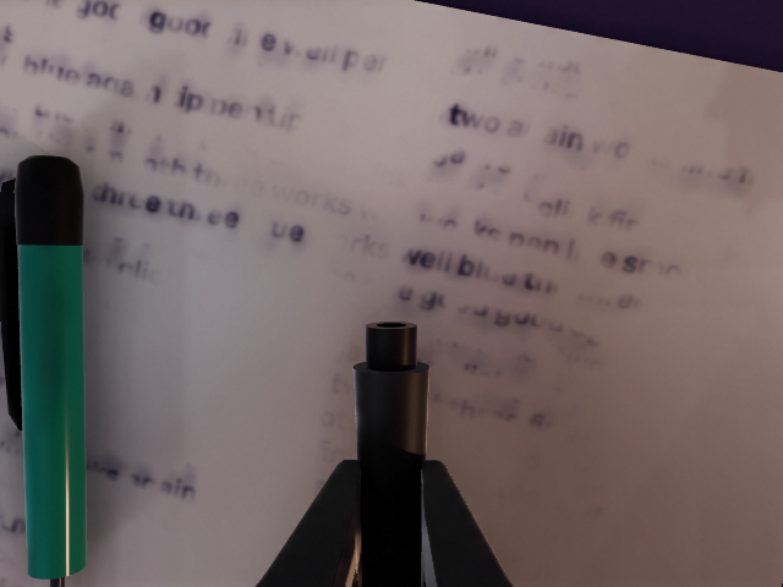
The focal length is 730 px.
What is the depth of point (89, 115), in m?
0.144
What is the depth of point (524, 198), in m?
0.142
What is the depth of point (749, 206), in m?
0.140
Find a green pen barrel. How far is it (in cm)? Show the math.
Location: (32, 267)
Edge pixels: (41, 155), (45, 579)
Apparent span = √((45 - 41)² + (579 - 155)²) = 424 px
Physical span ≈ 7.9 cm
Distance = focal length · physical span / apparent span = 730 · 7.9 / 424 = 13.6 cm
